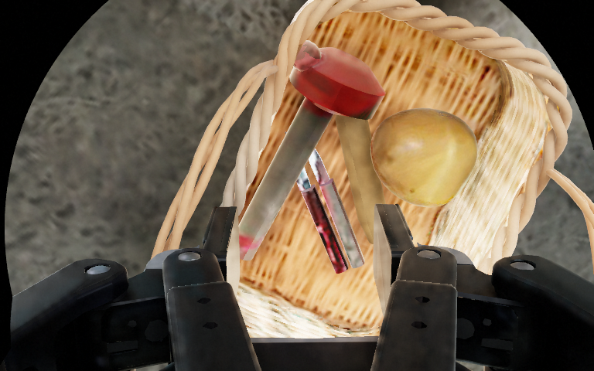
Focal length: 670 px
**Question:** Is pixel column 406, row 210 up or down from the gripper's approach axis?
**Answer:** In the gripper's own frame, the vertical direction toward pixel column 406, row 210 is down.

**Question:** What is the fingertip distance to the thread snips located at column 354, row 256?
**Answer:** It's 10.8 in.

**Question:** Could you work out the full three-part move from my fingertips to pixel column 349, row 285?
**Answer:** 1.4 in right, 5.4 in down and 10.2 in forward to get there.

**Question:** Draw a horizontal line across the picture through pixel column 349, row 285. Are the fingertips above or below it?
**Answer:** In the picture, the fingertips are above pixel column 349, row 285.

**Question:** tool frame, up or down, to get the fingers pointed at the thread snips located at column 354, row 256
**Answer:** In gripper coordinates, pointing straight at the thread snips located at column 354, row 256 requires the gripper to move down.

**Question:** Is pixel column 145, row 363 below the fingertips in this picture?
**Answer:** Yes.

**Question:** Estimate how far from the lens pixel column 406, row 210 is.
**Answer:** About 18.2 in.

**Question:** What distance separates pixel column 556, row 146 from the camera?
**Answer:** Pixel column 556, row 146 sits about 13.1 in away.

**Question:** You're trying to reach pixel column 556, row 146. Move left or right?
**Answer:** Right, that's it.

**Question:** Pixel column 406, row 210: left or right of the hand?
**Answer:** Right for pixel column 406, row 210.

